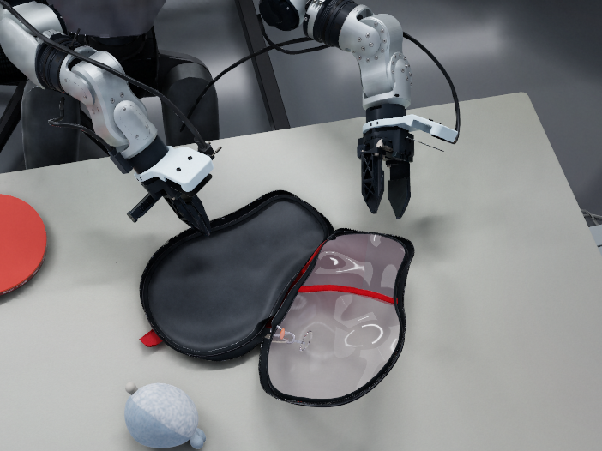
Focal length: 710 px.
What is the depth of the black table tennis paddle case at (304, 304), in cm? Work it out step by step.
True size ~ 33.7 cm
Opposite edges: (160, 247), (403, 343)
Size in pixels = sqrt((403 - 160)**2 + (343 - 247)**2) = 261 px
Depth = focal length * true size / size in pixels = 710 * 33.7 / 261 = 91.7 cm
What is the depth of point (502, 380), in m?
0.89
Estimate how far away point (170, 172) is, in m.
0.80
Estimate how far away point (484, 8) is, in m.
2.15
